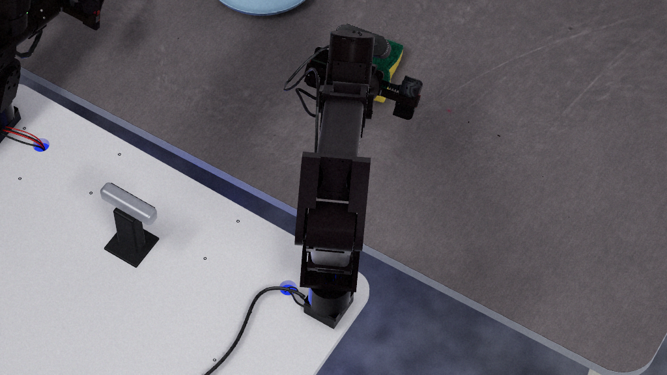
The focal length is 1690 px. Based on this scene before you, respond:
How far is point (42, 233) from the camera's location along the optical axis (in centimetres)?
253.1

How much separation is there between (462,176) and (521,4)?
349 mm

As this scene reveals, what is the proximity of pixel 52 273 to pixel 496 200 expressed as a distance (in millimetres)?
671

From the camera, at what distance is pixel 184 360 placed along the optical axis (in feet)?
7.955

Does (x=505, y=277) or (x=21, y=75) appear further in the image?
(x=21, y=75)

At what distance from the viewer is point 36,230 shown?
253.3cm

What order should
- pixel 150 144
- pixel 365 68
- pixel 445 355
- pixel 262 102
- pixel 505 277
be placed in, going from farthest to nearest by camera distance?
1. pixel 150 144
2. pixel 445 355
3. pixel 262 102
4. pixel 505 277
5. pixel 365 68

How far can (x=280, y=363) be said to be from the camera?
2.425 meters

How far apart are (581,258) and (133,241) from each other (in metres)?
0.661

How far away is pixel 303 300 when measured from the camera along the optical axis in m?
2.479

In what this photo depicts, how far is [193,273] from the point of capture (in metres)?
2.500

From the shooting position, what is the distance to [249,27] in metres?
2.726

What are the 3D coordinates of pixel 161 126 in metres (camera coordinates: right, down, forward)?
(-0.266, -0.094, 2.625)

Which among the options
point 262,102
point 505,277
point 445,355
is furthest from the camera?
point 445,355

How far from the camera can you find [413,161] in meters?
2.594

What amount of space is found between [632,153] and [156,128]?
735 mm

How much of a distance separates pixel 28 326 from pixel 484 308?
2.172 ft

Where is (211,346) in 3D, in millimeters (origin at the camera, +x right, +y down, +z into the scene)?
(-176, 229, 2437)

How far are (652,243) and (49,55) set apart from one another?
98.8 centimetres

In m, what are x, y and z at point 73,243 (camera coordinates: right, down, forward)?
(-0.388, 0.083, 2.523)

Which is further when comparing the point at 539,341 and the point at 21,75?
the point at 21,75

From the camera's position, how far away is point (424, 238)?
8.277 feet

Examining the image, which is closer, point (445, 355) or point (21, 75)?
point (445, 355)
